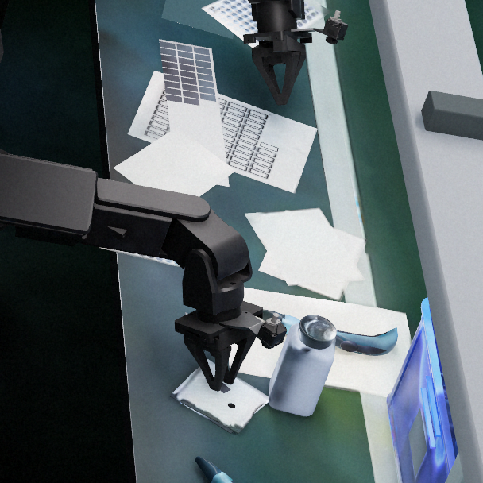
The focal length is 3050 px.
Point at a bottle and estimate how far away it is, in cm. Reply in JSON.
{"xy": [311, 374], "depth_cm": 387.0}
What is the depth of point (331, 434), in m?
3.908
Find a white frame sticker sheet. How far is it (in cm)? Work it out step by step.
Position in the image: (288, 162)
Edges: (222, 131), (305, 161)
Size in the image = √((305 - 222)² + (161 - 131)²) = 88 px
Physical size ≈ 12.6 cm
Distance from the camera = focal length · physical size / size in the image = 3050 · 12.6 / 88 = 436.7 cm
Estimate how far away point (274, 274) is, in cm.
412.0
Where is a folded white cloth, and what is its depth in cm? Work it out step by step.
Position in the image: (198, 392)
Edges: (188, 377), (252, 416)
Size in the image = √((252 - 188)² + (416 - 377)²) = 75 px
Physical size ≈ 9.8 cm
Distance from the camera = focal length · physical size / size in the image = 3050 · 9.8 / 75 = 398.5 cm
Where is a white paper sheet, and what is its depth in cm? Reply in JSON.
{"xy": [179, 171], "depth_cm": 422.8}
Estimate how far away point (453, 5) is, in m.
3.352
